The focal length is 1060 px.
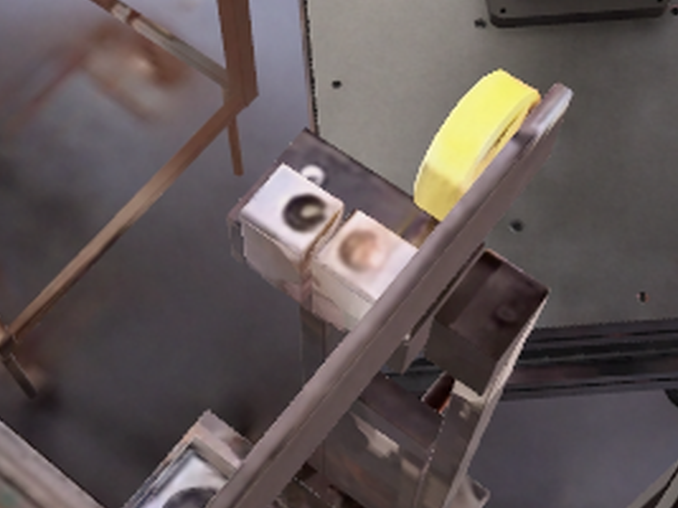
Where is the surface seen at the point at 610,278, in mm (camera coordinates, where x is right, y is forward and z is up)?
(229, 904, -21)

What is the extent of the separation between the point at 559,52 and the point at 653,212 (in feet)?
0.602

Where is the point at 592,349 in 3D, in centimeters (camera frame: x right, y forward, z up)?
(24.2, 102.1, -9.1)

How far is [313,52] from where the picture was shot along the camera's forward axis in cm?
100.8

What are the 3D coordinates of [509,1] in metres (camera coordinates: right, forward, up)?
(0.160, 1.018, 0.239)

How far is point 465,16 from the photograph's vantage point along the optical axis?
102.9 cm

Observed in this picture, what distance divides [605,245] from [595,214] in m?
0.030

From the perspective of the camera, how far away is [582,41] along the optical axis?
1.016 metres

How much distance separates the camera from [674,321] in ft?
2.937

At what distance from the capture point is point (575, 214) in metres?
0.932

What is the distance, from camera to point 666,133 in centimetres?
97.1

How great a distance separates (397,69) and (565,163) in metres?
0.179

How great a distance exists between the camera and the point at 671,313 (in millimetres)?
890

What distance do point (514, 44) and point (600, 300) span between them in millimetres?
271

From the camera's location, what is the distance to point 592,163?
0.955 meters

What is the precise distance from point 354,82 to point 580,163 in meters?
0.219

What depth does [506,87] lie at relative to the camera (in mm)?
325

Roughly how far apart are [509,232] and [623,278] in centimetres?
10.2
